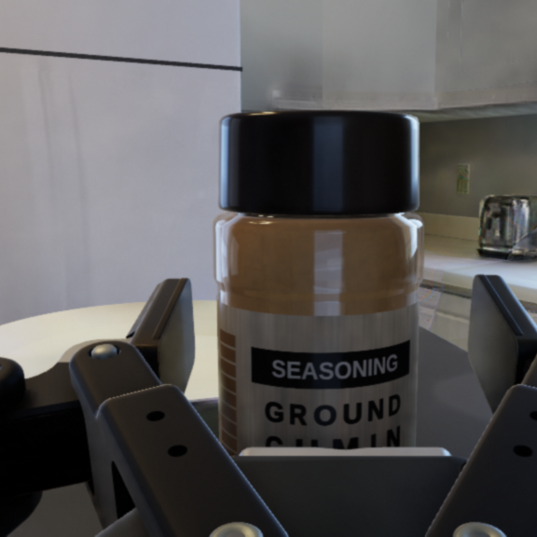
wrist cam: the point at <31, 345> above or below the jaws' center line, how far
In centimeters, please. A rough figure will do.

Down 8 centimetres

Which horizontal and vertical shift centers the end effector on the point at <475, 395>? In centimeters, please. A rough figure will do.

Right 6 centimetres, down 8 centimetres

The point at <440, 378> — how much sideways and how much up or down to line up? In centimeters, please. A rough figure will do.

Right 5 centimetres, down 8 centimetres

Going 5.3 centimetres along the direction the fingers point: short of the point at <475, 395> still? Yes or no?

Yes

How far must the arm move sideways so the gripper is aligned with the point at <31, 345>? In centimeters, please. A rough figure will do.

Left 13 centimetres

Please estimate how far the point at <31, 345> lies ahead of the gripper tips along its pointing axis. In centimeters, please. A rough figure will do.

13 centimetres

